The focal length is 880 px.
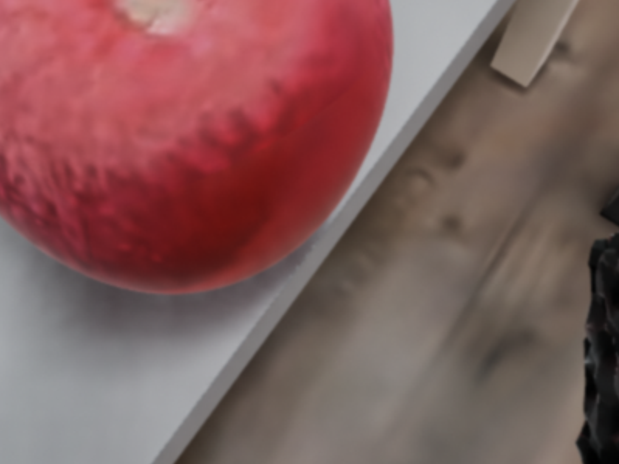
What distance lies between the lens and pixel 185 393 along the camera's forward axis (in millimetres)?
165

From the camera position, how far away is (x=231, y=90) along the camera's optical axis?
0.120 meters

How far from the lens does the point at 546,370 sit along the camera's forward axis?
0.920 meters

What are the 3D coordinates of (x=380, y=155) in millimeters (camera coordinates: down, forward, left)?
(-16, 184, -15)

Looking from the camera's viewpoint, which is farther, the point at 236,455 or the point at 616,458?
the point at 236,455

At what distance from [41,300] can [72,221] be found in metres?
0.052

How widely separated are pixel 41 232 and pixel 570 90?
98.4 cm

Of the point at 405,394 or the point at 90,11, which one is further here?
the point at 405,394

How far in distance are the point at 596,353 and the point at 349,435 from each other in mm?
835

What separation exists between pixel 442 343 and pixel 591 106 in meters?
0.338

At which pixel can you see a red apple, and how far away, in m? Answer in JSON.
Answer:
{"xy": [65, 103], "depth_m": 0.119}

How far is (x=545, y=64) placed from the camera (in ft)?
3.441

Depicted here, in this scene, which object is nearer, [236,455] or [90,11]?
[90,11]

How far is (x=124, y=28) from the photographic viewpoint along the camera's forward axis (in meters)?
0.126

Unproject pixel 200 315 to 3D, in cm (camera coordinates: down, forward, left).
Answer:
(1.6, 17.0, 2.1)

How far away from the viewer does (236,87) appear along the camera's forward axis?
4.73 inches

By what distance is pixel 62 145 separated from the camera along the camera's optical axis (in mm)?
119

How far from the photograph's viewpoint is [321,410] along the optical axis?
35.23 inches
